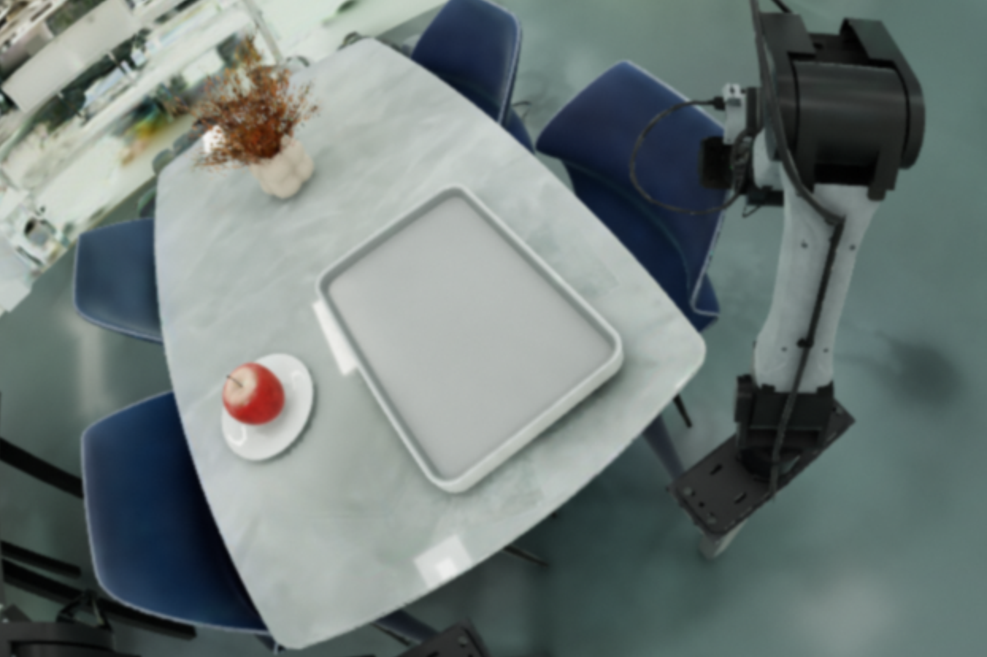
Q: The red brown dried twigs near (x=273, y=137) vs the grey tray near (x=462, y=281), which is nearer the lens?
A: The grey tray
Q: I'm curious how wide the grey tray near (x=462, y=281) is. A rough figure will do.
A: About 27 cm
